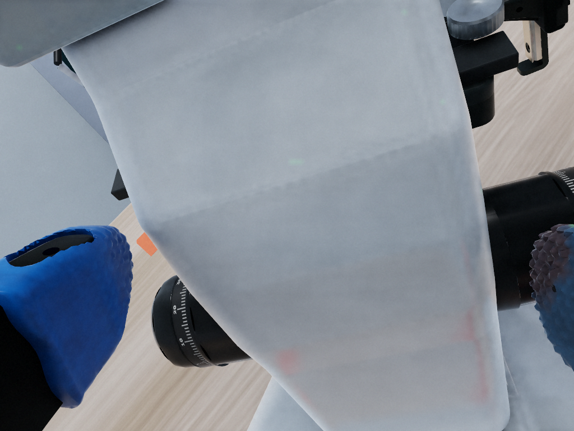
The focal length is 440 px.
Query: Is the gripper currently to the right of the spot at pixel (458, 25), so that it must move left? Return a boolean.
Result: false
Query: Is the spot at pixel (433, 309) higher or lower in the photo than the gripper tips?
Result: lower
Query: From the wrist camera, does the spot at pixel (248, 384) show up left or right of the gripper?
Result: left
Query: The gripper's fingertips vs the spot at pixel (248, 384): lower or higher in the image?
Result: higher
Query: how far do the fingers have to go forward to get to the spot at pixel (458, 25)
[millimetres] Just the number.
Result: 79
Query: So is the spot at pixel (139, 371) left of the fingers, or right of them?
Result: left
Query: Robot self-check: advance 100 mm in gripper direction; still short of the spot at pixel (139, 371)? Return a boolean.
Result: true
